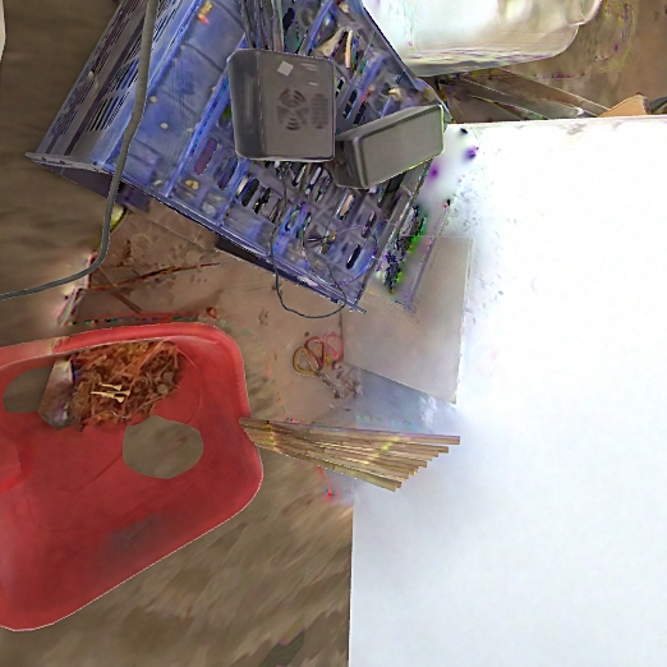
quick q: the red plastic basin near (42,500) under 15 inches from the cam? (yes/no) No.
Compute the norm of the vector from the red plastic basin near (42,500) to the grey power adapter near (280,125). ~31.5 inches.
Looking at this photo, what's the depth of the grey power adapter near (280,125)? ~12.8 inches.
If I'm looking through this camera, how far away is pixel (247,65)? ~12.0 inches.
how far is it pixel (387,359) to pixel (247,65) ~31.6 inches.
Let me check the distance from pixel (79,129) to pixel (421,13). ~21.2 inches.
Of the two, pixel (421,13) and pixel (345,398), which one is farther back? Pixel (345,398).
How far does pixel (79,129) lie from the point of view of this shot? ~16.7 inches.
